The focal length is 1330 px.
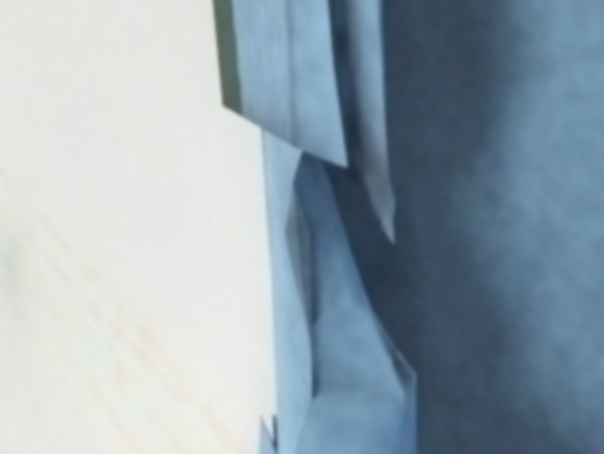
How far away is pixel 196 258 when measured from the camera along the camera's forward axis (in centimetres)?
23.7

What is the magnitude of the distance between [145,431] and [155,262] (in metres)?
0.04

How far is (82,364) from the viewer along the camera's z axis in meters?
0.28

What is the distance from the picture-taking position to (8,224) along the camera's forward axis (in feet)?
0.96

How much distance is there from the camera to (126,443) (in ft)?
0.91

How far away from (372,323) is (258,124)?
0.095 ft

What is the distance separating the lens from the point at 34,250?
0.28 m

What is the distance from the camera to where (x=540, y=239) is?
0.540ft

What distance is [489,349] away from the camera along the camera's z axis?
0.18m

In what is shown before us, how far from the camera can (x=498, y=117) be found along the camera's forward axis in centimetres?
16.4

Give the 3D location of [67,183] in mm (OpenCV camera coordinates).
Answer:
(-46, -9, 266)

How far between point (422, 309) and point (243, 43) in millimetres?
51

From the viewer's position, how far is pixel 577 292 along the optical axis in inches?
6.37

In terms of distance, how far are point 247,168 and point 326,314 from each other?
88 millimetres

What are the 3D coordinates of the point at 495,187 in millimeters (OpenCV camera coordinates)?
(25, -5, 168)

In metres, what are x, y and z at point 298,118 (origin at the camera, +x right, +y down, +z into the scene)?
(0.000, -0.010, 0.129)
